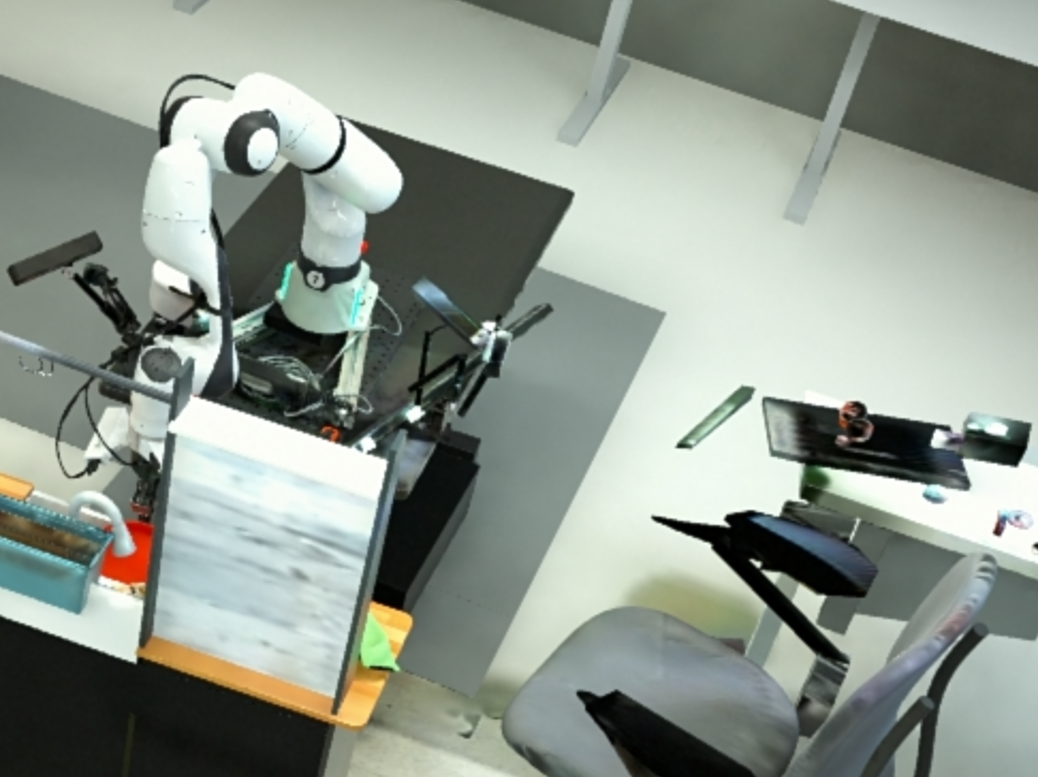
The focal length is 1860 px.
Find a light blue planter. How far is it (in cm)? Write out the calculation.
Location: (35, 545)
Opposite edges: (5, 589), (34, 506)
Apparent span = sqrt((34 - 5)^2 + (589 - 506)^2) = 88 px
Real span ≈ 14.5 cm
Depth = focal length * real span / apparent span = 1860 * 14.5 / 88 = 306.5 cm
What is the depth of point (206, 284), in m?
3.082
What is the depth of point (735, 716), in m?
3.284
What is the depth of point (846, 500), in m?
3.400
